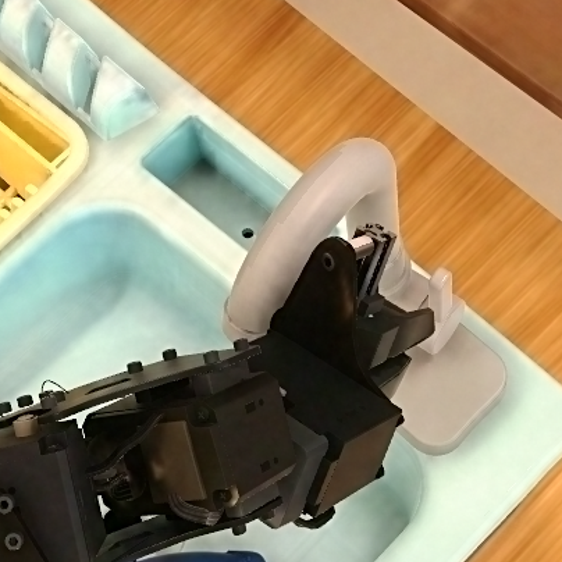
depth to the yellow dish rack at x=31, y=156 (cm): 73
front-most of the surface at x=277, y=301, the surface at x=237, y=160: surface at x=277, y=301
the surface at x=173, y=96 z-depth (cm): 74
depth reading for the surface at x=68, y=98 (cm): 73
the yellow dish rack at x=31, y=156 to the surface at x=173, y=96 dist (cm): 7
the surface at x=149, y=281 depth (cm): 75
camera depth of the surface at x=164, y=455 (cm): 43
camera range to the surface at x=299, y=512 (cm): 47
